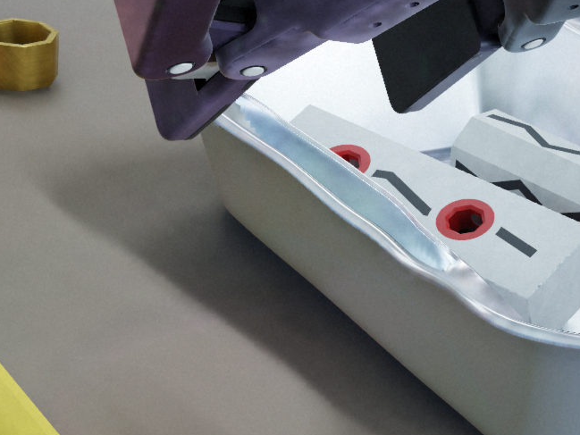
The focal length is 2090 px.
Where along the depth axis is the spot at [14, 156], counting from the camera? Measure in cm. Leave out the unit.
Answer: 65.2
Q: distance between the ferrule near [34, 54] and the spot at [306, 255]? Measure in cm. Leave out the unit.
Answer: 16.1
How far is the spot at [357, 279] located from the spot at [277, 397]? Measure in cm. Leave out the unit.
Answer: 4.1
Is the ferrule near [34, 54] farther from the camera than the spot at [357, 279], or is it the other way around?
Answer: ferrule near [34, 54]
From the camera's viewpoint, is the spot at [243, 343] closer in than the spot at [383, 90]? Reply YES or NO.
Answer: YES
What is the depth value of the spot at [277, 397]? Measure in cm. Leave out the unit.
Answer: 53.1
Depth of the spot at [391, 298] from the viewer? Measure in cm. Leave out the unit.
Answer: 53.7
